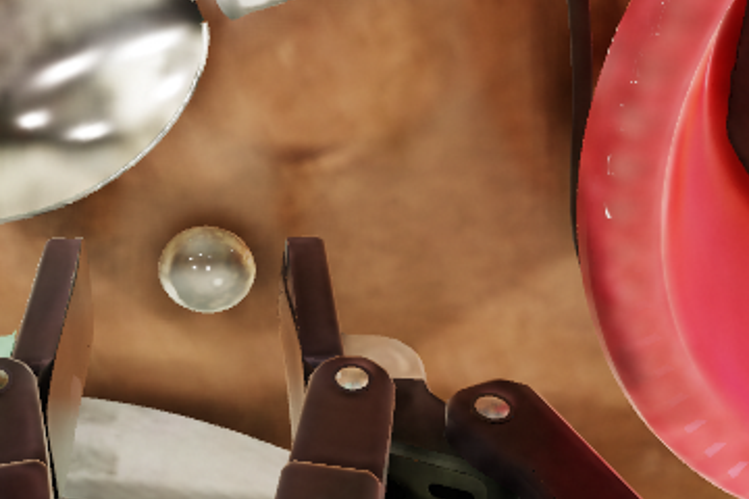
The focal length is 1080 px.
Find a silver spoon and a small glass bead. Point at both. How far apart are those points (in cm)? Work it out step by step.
Silver spoon: at (44, 115), depth ~ 19.0 cm
Small glass bead: at (202, 263), depth ~ 20.3 cm
Offset in the image plane ~ 3.8 cm
Depth offset = 20.3 - 19.0 = 1.3 cm
Total distance = sqrt(offset in the image plane**2 + depth offset**2) = sqrt(3.8**2 + 1.3**2) = 4.0 cm
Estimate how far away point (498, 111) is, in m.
0.20
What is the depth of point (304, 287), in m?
0.17
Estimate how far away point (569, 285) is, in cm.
21.5
